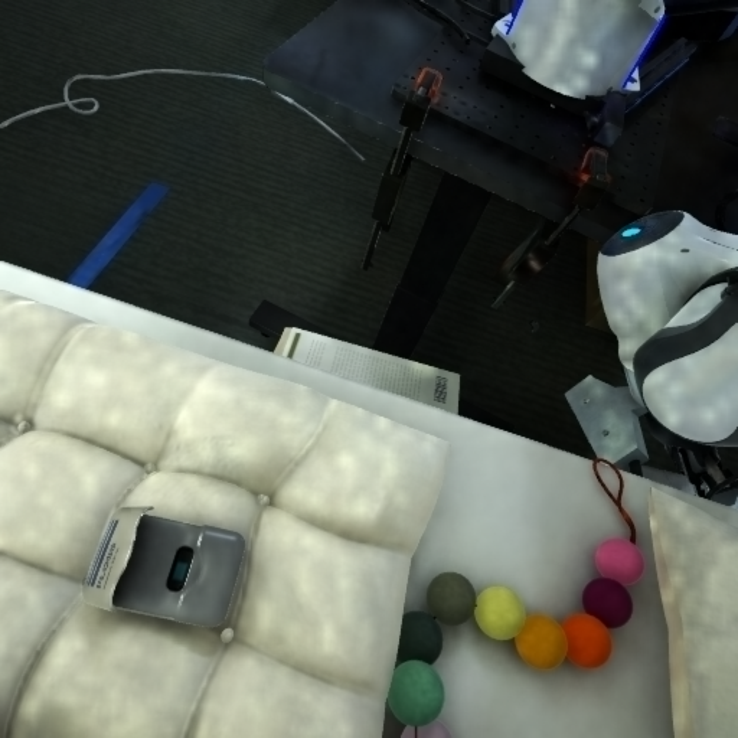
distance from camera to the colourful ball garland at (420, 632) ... 27.9 centimetres
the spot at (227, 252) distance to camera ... 137.7 centimetres
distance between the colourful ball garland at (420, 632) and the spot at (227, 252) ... 124.9 centimetres
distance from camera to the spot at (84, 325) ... 29.9 centimetres
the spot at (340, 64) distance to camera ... 59.2 centimetres
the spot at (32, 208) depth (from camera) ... 132.0 centimetres
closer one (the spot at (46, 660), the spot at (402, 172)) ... The spot at (46, 660)
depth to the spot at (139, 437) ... 26.8 centimetres
